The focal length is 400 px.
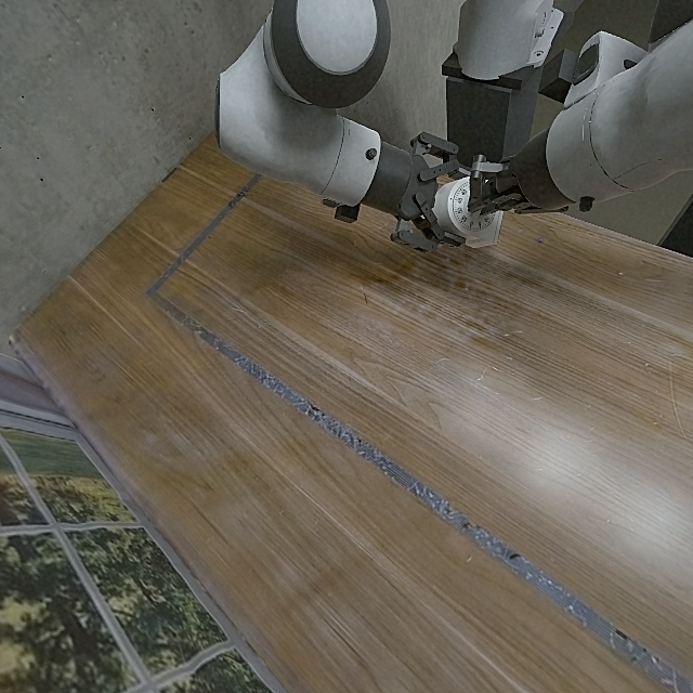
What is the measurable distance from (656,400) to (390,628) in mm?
413

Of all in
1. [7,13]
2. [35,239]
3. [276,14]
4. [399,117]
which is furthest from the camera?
[399,117]

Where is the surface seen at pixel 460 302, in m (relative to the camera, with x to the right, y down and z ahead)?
(0.172, -0.066, 0.593)

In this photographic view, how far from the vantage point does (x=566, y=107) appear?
328mm

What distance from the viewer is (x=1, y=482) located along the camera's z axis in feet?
1.470

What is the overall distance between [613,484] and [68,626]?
22.44 inches

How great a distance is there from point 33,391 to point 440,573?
0.735 meters

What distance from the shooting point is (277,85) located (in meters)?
0.416

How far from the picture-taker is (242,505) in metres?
0.549

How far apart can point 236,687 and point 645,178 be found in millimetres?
602

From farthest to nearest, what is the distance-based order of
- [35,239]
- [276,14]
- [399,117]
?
1. [399,117]
2. [35,239]
3. [276,14]

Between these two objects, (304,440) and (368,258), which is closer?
(304,440)

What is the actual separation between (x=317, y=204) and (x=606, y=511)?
0.651m

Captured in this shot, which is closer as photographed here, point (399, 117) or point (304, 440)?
point (304, 440)

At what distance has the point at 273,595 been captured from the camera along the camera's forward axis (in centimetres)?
49.2

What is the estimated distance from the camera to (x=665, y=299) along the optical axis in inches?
20.54

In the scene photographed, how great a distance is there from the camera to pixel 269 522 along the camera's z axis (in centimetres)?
53.0

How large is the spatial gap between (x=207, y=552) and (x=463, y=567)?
1.094 feet

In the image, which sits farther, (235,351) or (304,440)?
(235,351)

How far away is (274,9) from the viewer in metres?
0.305

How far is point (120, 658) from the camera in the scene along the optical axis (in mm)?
359

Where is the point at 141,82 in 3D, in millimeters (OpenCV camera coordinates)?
(-407, -523, 784)

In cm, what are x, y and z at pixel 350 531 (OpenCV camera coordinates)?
(0.5, 23.4, 50.0)
